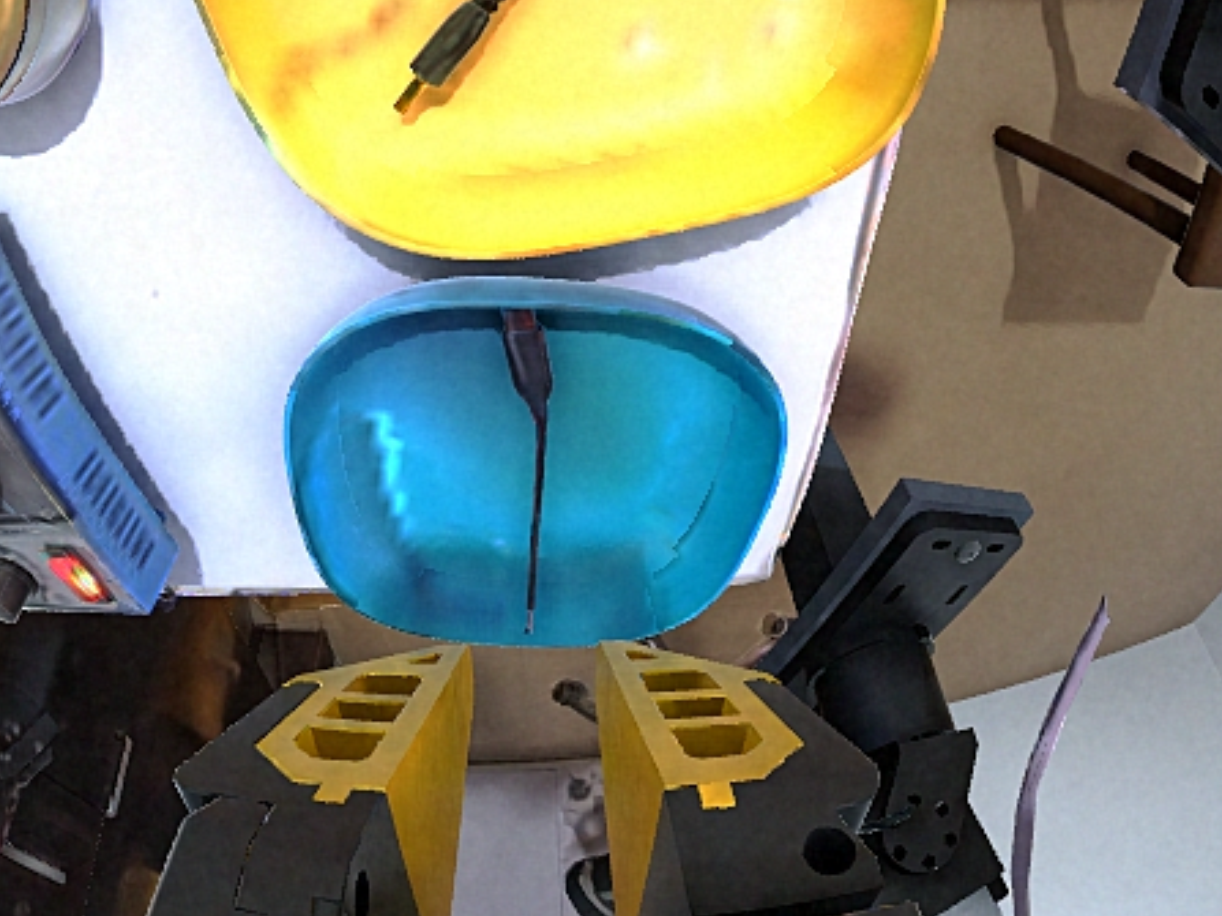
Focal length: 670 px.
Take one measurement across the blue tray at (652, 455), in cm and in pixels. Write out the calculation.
Physical span: about 14.3 cm
Edge pixels: (284, 448), (781, 476)
Span in the image = sqrt((781 - 284)^2 + (476 - 448)^2) = 498 px
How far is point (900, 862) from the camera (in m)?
0.19
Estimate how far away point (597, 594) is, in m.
0.25
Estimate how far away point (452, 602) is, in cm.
24.3
